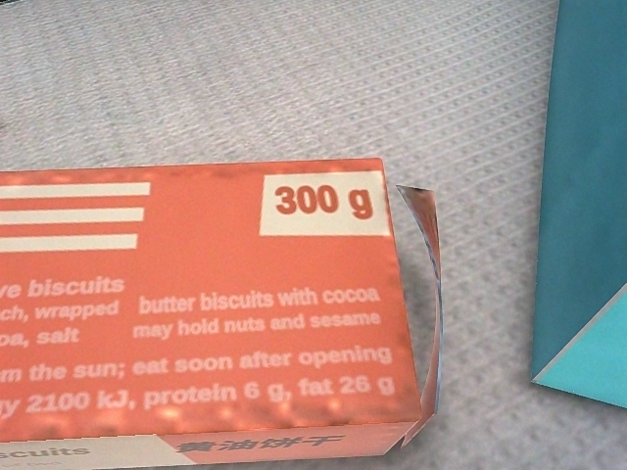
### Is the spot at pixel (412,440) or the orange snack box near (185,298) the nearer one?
That's the orange snack box near (185,298).

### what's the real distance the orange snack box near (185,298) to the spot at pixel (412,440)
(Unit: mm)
86mm

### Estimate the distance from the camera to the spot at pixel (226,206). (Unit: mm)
I'd estimate 134mm.

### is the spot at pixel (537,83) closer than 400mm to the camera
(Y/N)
Y

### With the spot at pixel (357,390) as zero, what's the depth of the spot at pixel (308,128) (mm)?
Around 117mm deeper.

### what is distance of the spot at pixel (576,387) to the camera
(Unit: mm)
Looks like 142mm.

